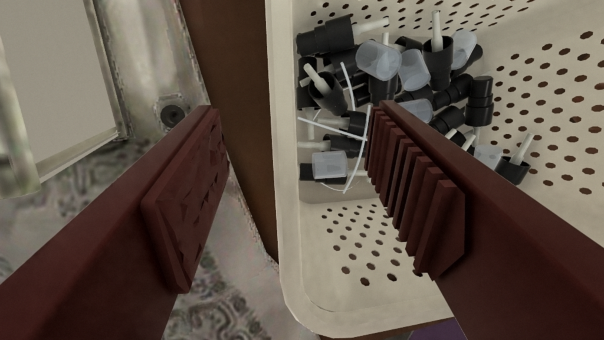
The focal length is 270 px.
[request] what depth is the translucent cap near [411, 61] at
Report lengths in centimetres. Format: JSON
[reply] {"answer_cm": 17}
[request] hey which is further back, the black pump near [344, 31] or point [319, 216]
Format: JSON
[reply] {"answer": "point [319, 216]"}
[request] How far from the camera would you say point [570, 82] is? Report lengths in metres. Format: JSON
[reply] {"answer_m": 0.16}
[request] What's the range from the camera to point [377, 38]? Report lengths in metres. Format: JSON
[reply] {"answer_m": 0.19}
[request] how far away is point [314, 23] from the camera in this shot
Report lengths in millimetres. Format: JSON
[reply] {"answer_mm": 164}
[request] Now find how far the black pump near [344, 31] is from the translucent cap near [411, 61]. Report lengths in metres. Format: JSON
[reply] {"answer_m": 0.05}
